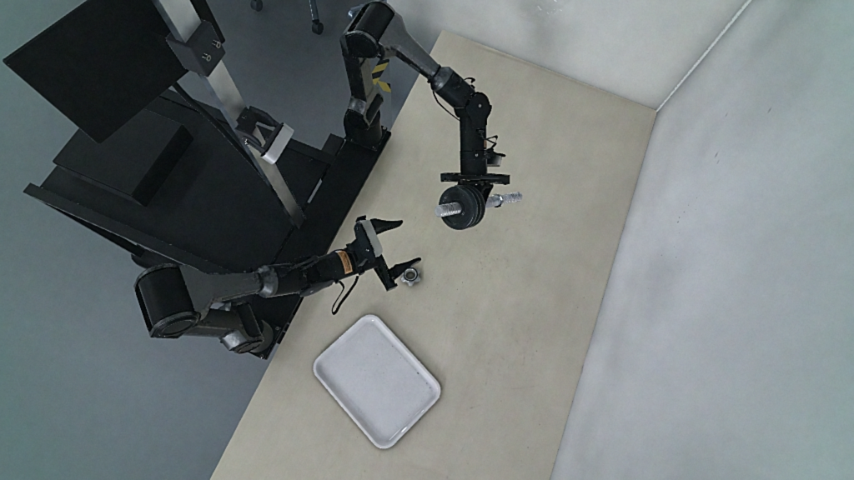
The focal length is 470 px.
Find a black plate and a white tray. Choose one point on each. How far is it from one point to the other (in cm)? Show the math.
Black plate: pixel (470, 205), depth ≈ 96.8 cm
White tray: pixel (364, 361), depth ≈ 112.6 cm
Offset in the image plane ≈ 43.3 cm
Depth offset = 112.6 − 96.8 = 15.8 cm
Distance = √(offset in the image plane² + depth offset²) = √(43.3² + 15.8²) = 46.1 cm
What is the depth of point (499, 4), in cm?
131.4
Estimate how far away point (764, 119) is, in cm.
76.0
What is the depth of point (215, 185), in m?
1.265
